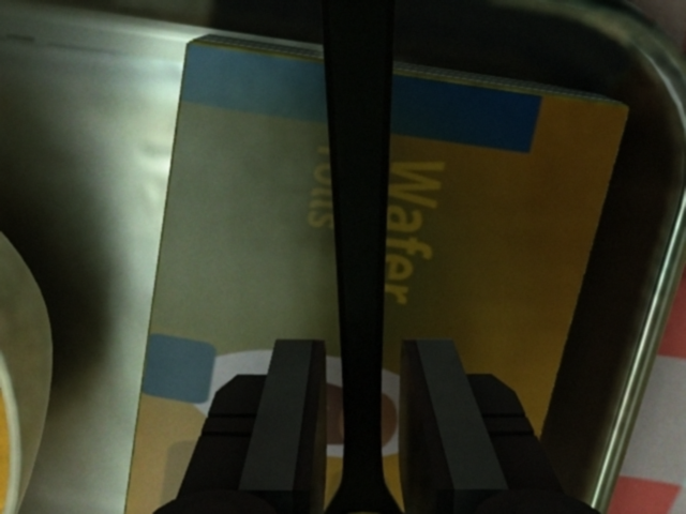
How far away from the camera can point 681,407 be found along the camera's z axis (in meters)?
0.202

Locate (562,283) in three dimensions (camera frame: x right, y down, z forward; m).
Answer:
(0.048, 0.006, 0.163)

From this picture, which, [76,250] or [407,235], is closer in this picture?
[407,235]

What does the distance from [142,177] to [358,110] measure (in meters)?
0.098

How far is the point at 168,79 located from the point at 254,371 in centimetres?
6.9

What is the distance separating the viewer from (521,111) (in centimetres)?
15.0

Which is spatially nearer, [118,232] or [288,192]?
[288,192]

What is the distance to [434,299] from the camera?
0.164 meters

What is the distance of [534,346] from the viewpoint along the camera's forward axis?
16.8cm

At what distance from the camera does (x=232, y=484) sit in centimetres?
7.6

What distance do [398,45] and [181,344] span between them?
8.2 cm

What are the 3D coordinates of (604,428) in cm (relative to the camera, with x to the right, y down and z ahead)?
(6.4, 4.2, 18.4)

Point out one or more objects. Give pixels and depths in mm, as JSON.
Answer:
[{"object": "spoon", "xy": [356, 116], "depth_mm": 94}]

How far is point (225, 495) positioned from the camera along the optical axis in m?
0.066

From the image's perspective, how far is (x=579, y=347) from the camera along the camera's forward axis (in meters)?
0.187

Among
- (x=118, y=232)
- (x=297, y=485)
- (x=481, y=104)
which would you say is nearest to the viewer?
(x=297, y=485)

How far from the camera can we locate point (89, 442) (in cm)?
20.2

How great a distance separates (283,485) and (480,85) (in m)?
0.102
